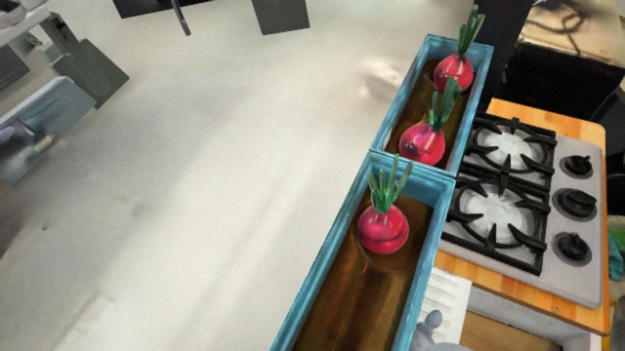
Camera distance of the red radish toy at pixel <386, 236>?
=> 0.349 m
Now find how far the red radish toy at pixel <386, 236> is from the stove knob at pixel <578, 247>.
=> 0.308 m
How far off is the stove knob at pixel <578, 247> from whoever took this picture?
=> 0.469 m
Report the depth value at the point at <499, 347>.
=> 0.505 m
